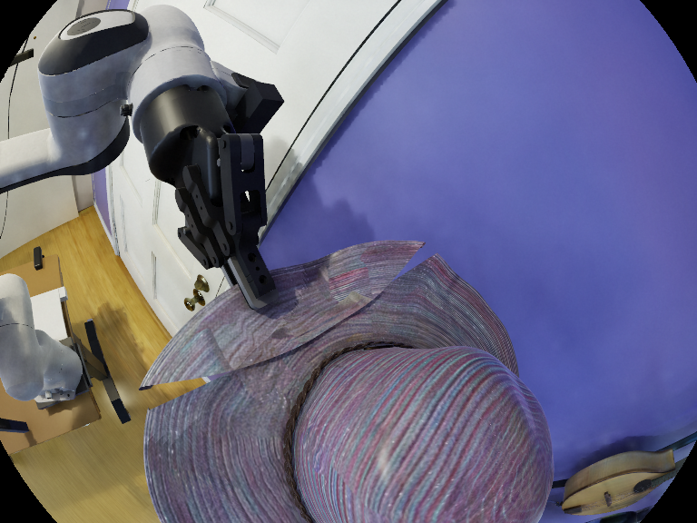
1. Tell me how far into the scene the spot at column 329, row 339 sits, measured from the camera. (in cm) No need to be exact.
about 18cm
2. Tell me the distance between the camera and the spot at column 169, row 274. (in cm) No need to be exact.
about 93cm
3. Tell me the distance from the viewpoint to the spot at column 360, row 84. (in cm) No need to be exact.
about 29cm
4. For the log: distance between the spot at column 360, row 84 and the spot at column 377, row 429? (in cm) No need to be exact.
about 35cm
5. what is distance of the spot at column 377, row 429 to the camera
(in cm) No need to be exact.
about 10cm
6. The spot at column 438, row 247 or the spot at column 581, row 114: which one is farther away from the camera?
the spot at column 438, row 247
